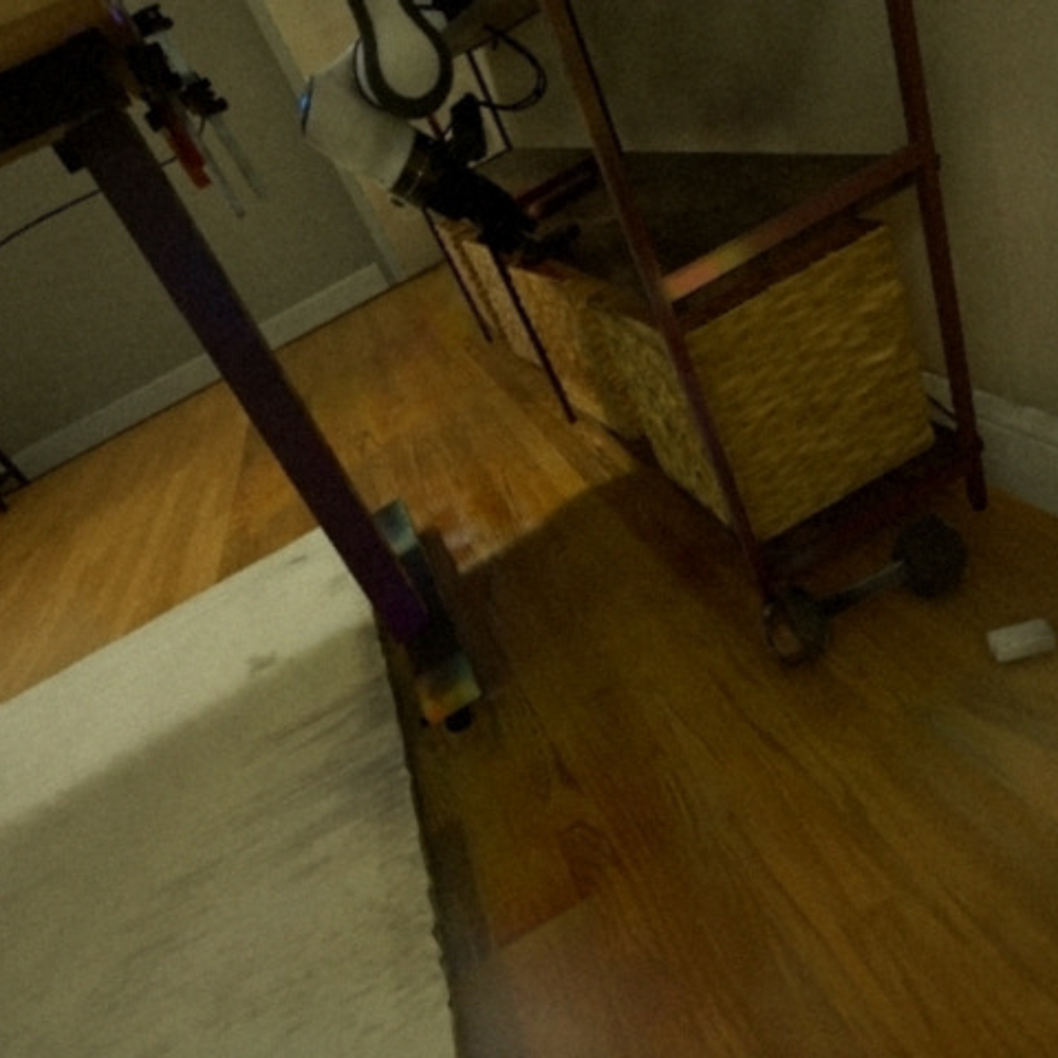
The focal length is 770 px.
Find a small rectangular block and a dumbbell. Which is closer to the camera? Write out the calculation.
Small rectangular block: pixel (1010, 640), depth ≈ 80.8 cm
Dumbbell: pixel (799, 638), depth ≈ 89.5 cm
Depths: 80.8 < 89.5
Closer: small rectangular block
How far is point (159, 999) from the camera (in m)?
0.913
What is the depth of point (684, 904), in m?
0.754
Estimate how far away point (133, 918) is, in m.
1.043
